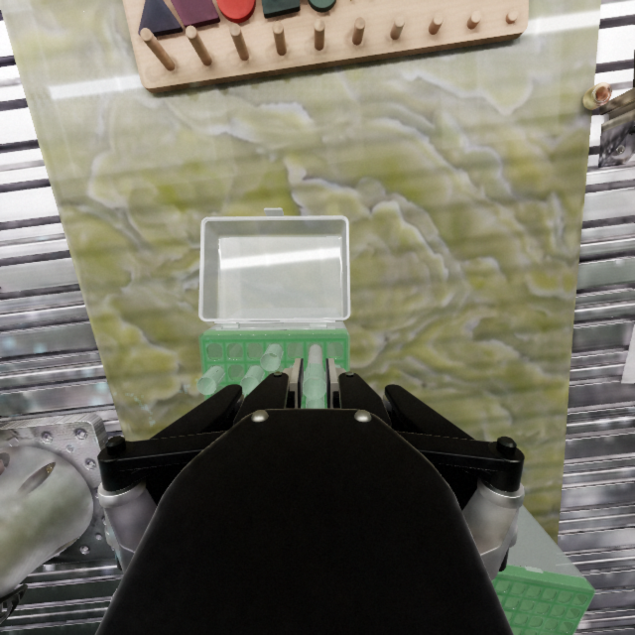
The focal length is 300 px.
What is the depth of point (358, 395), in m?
0.128
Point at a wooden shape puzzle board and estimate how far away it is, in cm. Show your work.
Pixel: (297, 38)
Endpoints: (132, 46), (468, 46)
Apparent span = 468 - 132 = 336 px
Physical span ~ 34.4 cm
Distance from the camera = focal length * physical span / apparent span = 300 * 34.4 / 336 = 30.7 cm
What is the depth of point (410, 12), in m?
0.299
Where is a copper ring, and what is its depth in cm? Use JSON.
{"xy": [600, 91], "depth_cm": 31.8}
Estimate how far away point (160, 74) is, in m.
0.310
